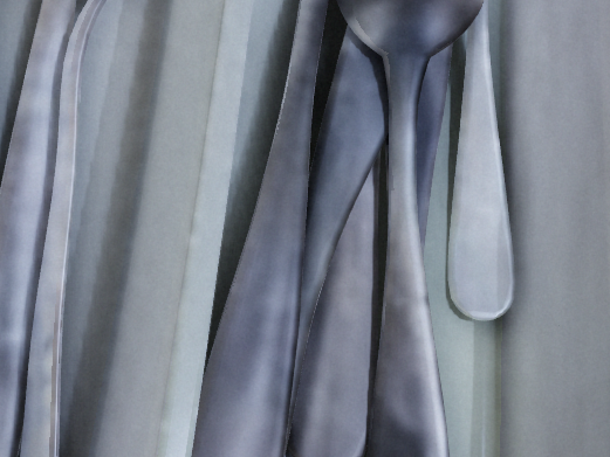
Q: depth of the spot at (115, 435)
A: The spot at (115, 435) appears at a camera distance of 15.6 centimeters.
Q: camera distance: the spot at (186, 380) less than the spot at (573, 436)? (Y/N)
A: Y.
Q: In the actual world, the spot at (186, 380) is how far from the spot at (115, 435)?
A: The 3D distance between the spot at (186, 380) and the spot at (115, 435) comes to 2.9 centimeters.
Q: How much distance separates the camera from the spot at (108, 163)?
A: From the viewpoint of this photo, the spot at (108, 163) is 18.2 centimeters away.
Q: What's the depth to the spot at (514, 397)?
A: Along the camera's viewing axis, the spot at (514, 397) is 19.7 centimeters out.
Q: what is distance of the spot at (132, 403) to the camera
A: The spot at (132, 403) appears at a camera distance of 15.1 centimeters.
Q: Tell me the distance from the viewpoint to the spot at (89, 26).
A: The image puts the spot at (89, 26) at a depth of 16.8 centimeters.
